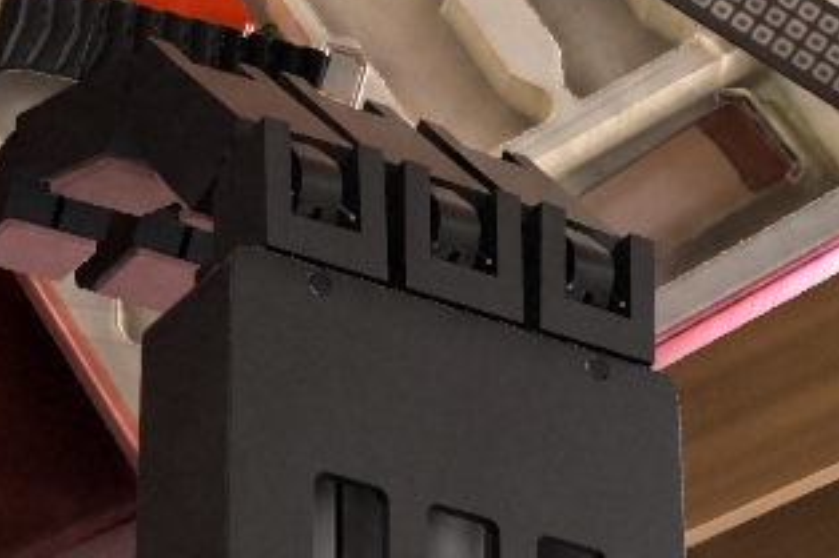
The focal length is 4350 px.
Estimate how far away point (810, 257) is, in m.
1.090
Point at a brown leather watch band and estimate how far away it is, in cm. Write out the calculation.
Location: (706, 156)
Endpoints: (662, 140), (721, 221)
Apparent size = √((721 − 662)² + (221 − 140)²) = 100 px
True size ≈ 2.6 cm
Depth = focal length × true size ÷ apparent size = 4350 × 2.6 ÷ 100 = 113.1 cm
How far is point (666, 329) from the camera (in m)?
1.084
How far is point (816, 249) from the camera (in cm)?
109.1
